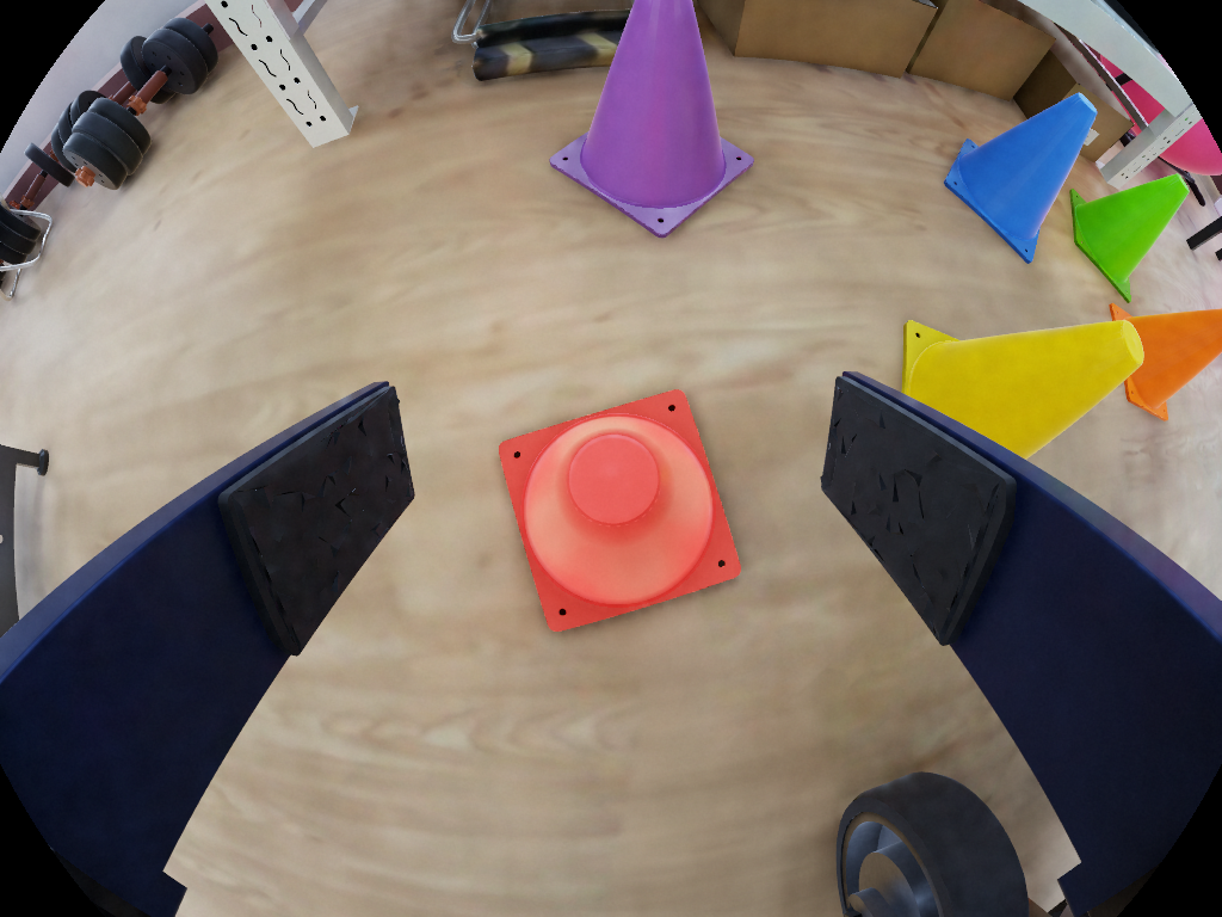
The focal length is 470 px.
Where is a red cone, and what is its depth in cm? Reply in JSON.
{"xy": [592, 480], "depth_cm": 12.7}
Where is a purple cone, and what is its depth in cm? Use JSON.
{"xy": [670, 146], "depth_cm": 27.9}
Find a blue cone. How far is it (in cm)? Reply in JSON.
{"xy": [1035, 147], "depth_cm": 24.1}
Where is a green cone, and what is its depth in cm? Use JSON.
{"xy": [1092, 233], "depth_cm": 31.6}
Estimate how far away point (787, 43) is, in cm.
34.6
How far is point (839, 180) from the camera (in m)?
0.34
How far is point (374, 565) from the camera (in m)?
0.30
